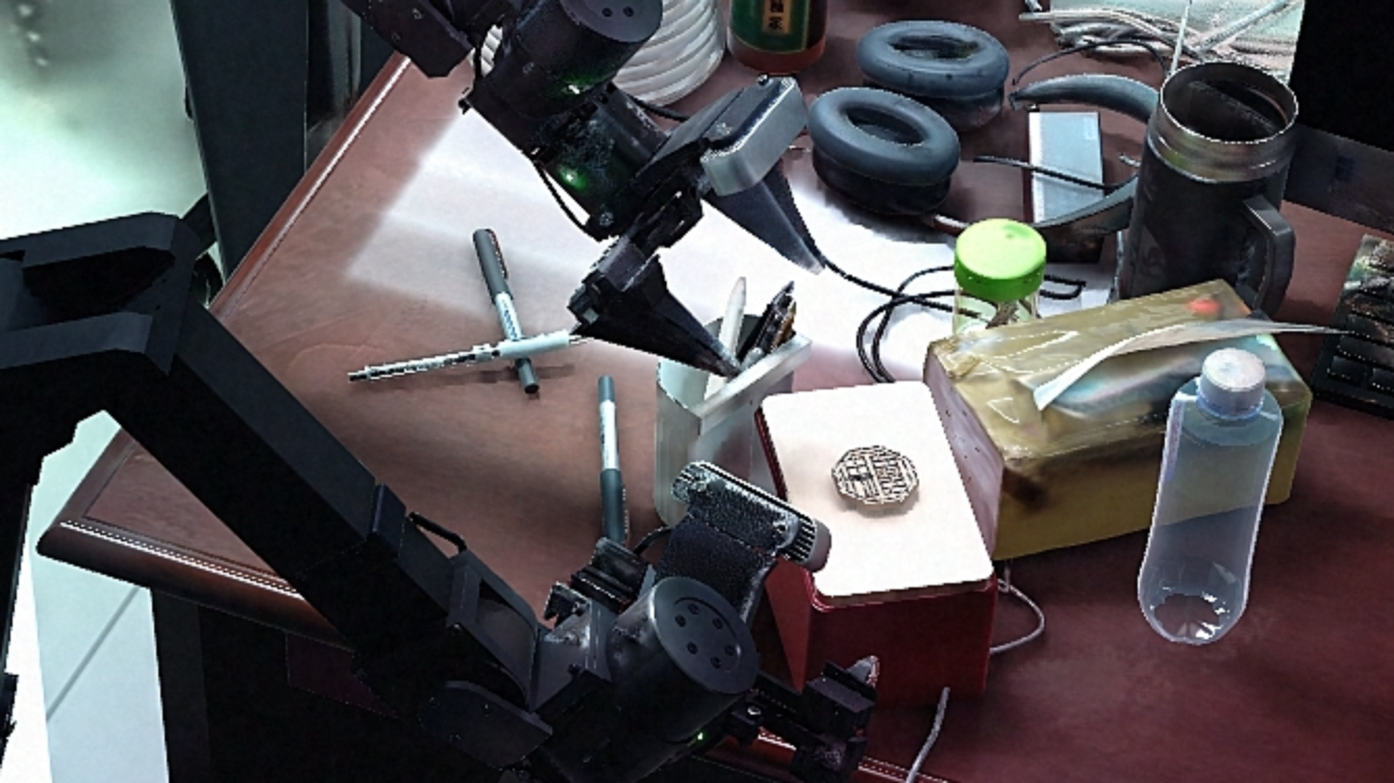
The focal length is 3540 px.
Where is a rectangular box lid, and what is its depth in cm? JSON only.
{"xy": [886, 436], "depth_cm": 183.1}
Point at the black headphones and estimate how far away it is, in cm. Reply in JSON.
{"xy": [907, 80], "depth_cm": 211.4}
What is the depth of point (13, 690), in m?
1.614
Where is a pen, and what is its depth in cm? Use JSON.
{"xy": [542, 344], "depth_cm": 198.0}
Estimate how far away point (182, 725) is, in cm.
205.2
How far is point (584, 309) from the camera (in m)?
1.734
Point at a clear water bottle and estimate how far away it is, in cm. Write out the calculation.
Position in the image: (1215, 544)
Edge pixels: (1156, 503), (1258, 522)
Apparent size = √((1258 − 1156)² + (522 − 503)²) = 104 px
Real size ≈ 5.1 cm
Distance = focal length × real size / apparent size = 3540 × 5.1 / 104 = 173.6 cm
